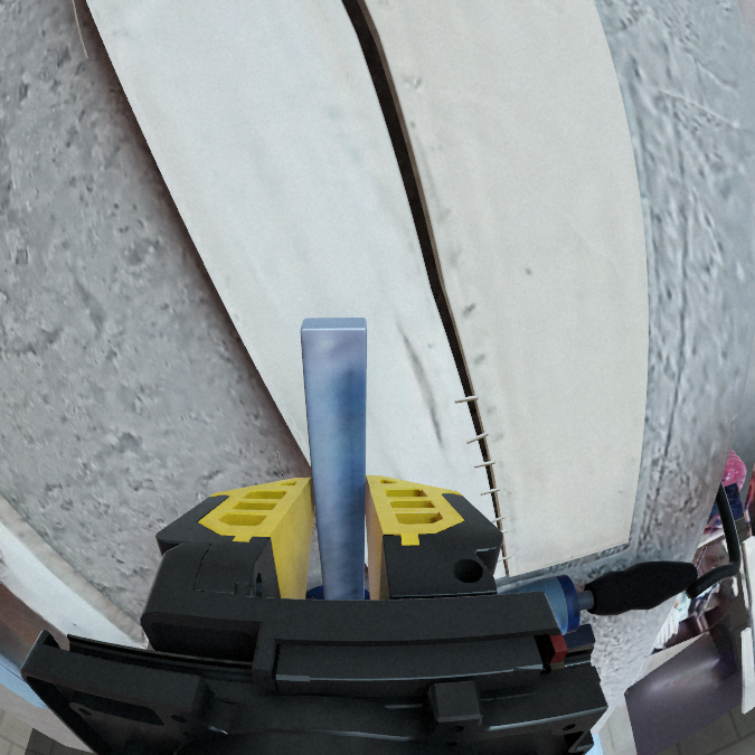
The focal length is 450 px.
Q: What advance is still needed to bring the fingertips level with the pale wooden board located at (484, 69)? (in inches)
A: 0.8 inches
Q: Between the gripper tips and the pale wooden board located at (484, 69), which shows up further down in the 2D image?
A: the gripper tips
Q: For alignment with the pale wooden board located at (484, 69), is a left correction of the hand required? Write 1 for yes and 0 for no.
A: 0
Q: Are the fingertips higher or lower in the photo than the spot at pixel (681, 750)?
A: higher
